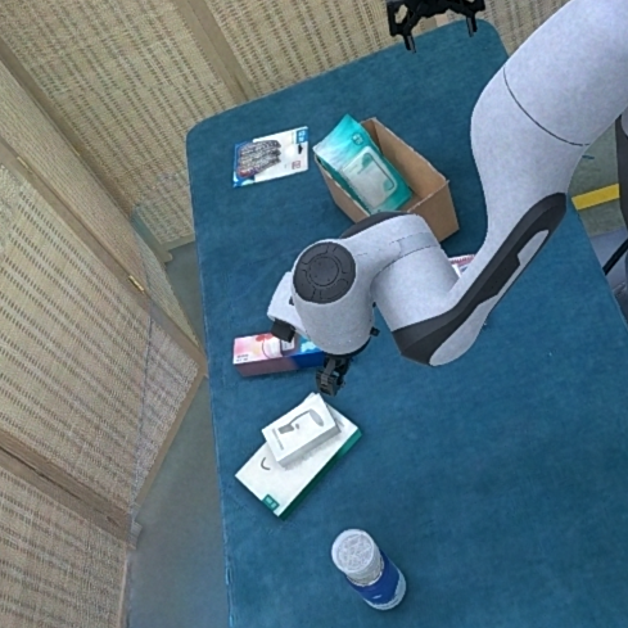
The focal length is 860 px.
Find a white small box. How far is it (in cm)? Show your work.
Position in the image: (288, 434)
Edges: (271, 449), (330, 412)
Size in the image = √((330 - 271)² + (449 - 412)²) = 70 px
Real size ≈ 11.3 cm
Distance = focal length × real size / size in the image = 860 × 11.3 / 70 = 138.8 cm
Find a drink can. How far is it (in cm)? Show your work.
Position in the image: (388, 583)
Edges: (360, 596), (396, 567)
Size in the image = √((396 - 360)² + (596 - 567)²) = 46 px
Real size ≈ 6.5 cm
Distance = focal length × real size / size in the image = 860 × 6.5 / 46 = 121.5 cm
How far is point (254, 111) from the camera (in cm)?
189.5
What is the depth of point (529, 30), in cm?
243.5
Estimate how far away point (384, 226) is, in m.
0.954
